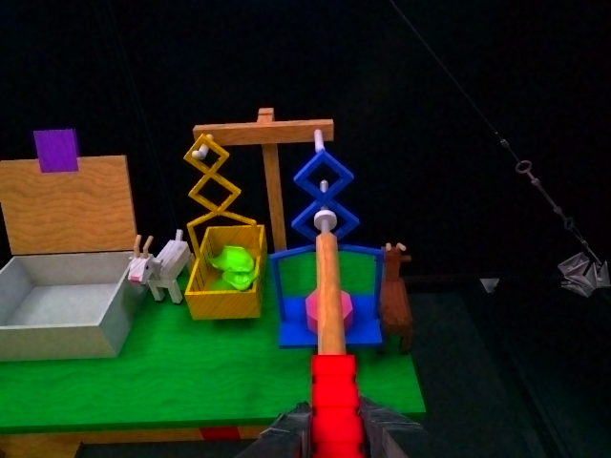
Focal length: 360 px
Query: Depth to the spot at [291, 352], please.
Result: ~12.0 in
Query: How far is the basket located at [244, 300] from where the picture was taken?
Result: ~11.8 in
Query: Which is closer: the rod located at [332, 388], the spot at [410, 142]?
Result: The rod located at [332, 388]
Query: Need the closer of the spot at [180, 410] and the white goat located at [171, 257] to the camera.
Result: The spot at [180, 410]
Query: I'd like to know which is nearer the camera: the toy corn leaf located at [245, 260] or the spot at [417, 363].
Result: The toy corn leaf located at [245, 260]
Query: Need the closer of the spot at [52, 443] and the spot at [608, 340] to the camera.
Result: The spot at [52, 443]
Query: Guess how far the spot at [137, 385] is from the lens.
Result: ~11.3 in
